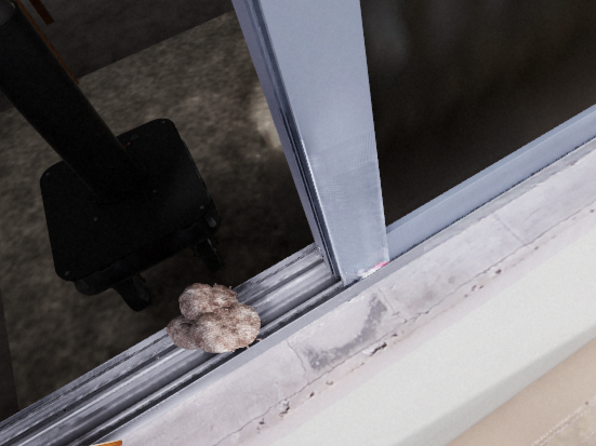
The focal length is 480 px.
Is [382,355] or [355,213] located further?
[382,355]

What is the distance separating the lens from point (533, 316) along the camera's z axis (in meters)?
0.747

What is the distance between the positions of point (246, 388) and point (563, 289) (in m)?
0.523

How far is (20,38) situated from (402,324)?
1129 mm

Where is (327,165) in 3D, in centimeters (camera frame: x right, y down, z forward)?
(2.2, -4.2, 34.8)

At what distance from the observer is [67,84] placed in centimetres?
130.1

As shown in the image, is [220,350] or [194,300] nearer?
[220,350]

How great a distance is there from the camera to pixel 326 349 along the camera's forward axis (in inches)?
19.56

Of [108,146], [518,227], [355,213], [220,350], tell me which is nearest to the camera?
[355,213]

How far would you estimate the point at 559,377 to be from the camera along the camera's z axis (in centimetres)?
132.8

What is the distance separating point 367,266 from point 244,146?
1.740 m

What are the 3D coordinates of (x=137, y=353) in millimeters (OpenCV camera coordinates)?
(-169, 139, 531)

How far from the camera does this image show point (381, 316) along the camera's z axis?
0.503 metres

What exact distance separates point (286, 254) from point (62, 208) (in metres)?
0.748

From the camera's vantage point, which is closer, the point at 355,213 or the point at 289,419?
the point at 355,213

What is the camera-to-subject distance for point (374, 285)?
51.6 centimetres

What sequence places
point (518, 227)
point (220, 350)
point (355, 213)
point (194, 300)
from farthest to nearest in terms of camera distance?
point (518, 227), point (194, 300), point (220, 350), point (355, 213)

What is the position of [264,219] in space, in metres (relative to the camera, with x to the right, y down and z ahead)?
(-0.129, -0.013, 1.902)

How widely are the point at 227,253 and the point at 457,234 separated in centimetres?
139.6

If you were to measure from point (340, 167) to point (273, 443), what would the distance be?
0.324 meters

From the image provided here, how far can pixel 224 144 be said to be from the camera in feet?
7.185

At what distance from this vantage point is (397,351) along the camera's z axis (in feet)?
1.672

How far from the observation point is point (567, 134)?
501mm
